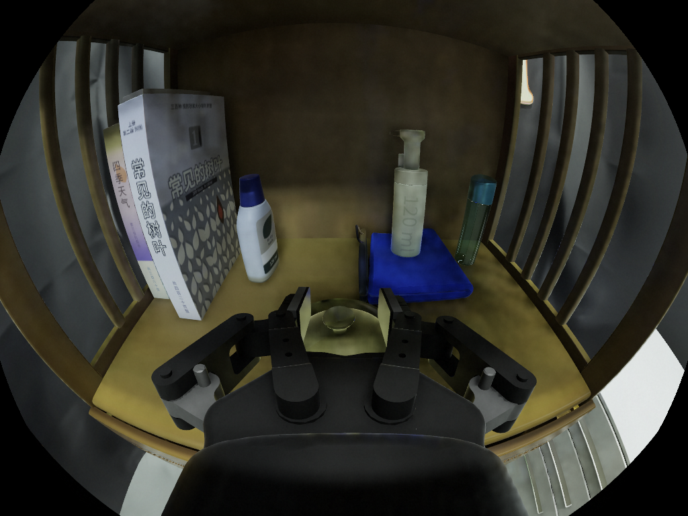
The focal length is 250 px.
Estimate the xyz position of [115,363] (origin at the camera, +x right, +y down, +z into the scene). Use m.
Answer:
(-0.261, 0.121, 0.178)

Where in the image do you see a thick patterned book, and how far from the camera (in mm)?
(177, 156), 193 mm

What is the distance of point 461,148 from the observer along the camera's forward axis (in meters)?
0.343

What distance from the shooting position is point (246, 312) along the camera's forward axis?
0.890 ft

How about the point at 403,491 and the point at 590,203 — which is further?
the point at 590,203

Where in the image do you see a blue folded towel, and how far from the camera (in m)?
(444,282), 0.283 m

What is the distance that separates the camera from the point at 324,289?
310mm

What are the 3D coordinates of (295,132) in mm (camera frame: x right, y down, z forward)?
(-72, -187, 331)

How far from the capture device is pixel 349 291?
1.008 ft

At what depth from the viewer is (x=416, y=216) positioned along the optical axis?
1.060 feet

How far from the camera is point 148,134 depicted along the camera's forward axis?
14.3 cm

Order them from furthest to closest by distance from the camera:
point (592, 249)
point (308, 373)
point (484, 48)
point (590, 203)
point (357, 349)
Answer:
point (590, 203)
point (484, 48)
point (592, 249)
point (357, 349)
point (308, 373)

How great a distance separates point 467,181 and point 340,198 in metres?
0.221

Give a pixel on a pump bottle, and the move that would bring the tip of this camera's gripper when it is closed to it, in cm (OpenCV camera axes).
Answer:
(403, 245), offset (8.4, -4.7, 19.1)

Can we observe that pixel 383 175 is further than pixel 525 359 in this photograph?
Yes

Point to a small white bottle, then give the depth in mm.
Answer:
(263, 261), 305 mm

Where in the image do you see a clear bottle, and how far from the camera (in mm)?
[472, 234], 327 mm

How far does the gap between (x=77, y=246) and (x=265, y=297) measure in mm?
235

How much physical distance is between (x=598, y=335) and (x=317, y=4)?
128.5 cm

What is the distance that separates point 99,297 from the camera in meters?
0.176

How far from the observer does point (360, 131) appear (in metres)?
0.333

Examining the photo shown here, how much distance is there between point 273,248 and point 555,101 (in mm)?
1132
